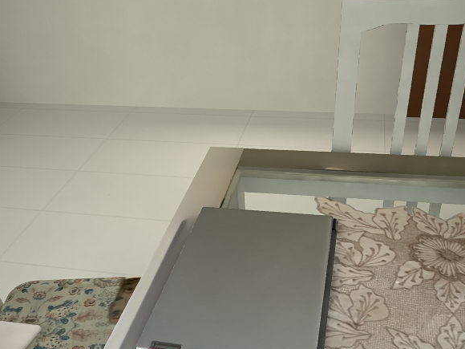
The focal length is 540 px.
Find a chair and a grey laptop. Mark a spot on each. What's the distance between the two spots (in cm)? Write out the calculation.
Chair: at (434, 11), depth ≈ 104.4 cm
Grey laptop: at (260, 295), depth ≈ 81.7 cm
Difference across the image ≈ 64.3 cm
Depth difference = 104.4 − 81.7 = 22.7 cm
Straight-line distance = √(difference across the image² + depth difference²) = √(64.3² + 22.7²) = 68.2 cm
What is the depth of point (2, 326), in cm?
120.9
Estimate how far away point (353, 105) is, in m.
1.173
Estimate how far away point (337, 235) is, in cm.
95.4
